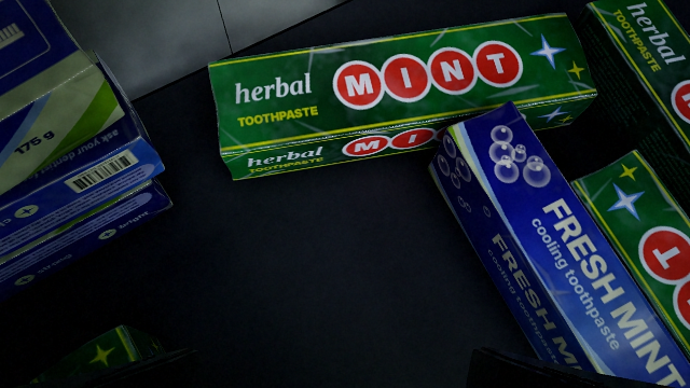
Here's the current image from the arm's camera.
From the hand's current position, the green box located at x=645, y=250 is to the right.
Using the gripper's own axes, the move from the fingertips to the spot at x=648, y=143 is 14.9 cm right, 3.8 cm down and 16.5 cm forward.
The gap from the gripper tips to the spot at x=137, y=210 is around 17.9 cm.
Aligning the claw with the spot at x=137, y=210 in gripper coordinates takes 9.5 cm left and 6.0 cm down.
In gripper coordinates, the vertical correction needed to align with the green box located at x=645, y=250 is 5.9 cm down.
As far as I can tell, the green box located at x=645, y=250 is 22.8 cm from the camera.
